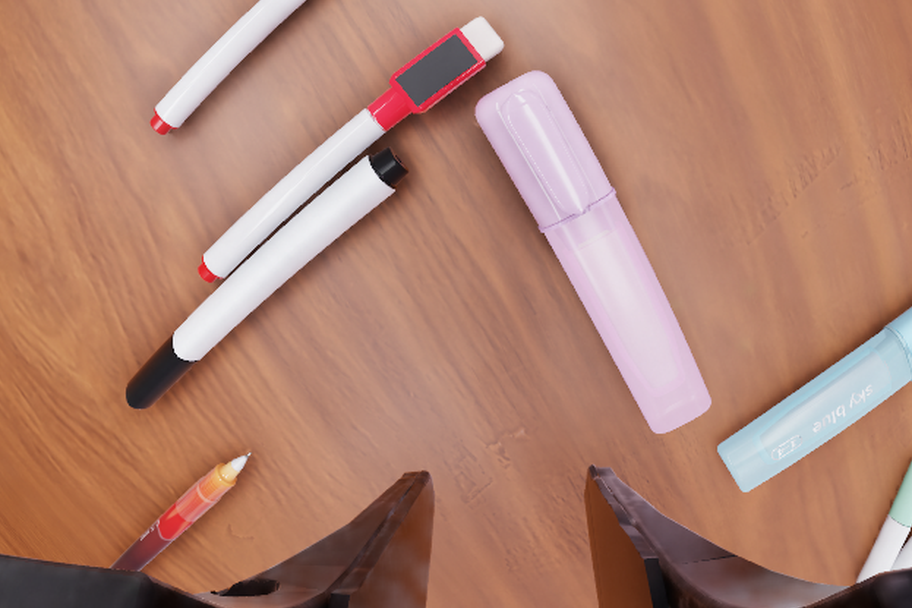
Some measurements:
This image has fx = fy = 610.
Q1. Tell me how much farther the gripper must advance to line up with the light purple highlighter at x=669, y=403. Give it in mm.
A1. 41

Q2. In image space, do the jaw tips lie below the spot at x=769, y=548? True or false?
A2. False.

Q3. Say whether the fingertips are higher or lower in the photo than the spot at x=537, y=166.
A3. Lower.

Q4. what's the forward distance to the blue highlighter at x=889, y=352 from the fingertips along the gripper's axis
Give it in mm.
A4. 50

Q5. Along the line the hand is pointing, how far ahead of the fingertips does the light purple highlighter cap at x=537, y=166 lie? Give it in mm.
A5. 63

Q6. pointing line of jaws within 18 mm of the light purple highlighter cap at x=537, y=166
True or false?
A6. False.

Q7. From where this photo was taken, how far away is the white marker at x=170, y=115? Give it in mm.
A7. 147

